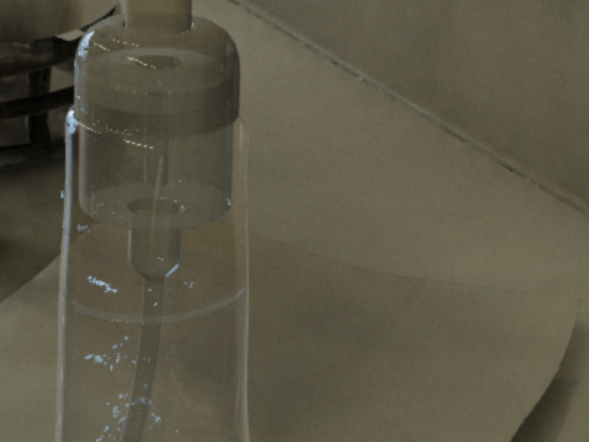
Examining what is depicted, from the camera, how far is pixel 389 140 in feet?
3.878

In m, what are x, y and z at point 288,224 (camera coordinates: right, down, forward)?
(-0.002, 0.001, 1.097)

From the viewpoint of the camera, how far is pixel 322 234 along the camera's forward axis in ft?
3.571

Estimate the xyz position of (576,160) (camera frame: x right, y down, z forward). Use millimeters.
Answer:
(98, -21, 1130)

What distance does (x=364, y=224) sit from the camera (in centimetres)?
109.9

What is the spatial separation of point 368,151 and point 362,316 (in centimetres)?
18.6

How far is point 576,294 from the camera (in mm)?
1045

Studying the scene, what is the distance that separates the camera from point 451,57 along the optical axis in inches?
47.19

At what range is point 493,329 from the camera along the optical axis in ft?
3.218

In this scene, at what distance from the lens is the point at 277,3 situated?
132.0cm

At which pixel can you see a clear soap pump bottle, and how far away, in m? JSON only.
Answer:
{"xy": [131, 240], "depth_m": 0.834}

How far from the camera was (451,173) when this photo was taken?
1.150 meters
